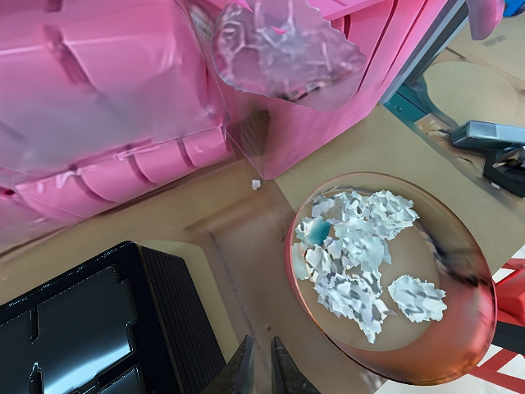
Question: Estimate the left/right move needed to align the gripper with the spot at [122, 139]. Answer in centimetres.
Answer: Approximately 20.0 cm left.

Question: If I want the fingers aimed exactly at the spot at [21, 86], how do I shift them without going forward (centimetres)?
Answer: Slide 22.4 cm left and 15.5 cm up.

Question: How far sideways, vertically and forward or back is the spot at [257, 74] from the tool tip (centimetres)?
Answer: That's 0.4 cm left, 16.2 cm up and 10.1 cm forward.

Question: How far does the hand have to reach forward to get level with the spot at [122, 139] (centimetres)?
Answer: 18.1 cm or so.

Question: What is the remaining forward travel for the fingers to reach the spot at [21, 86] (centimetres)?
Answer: 10.8 cm from the fingertips.

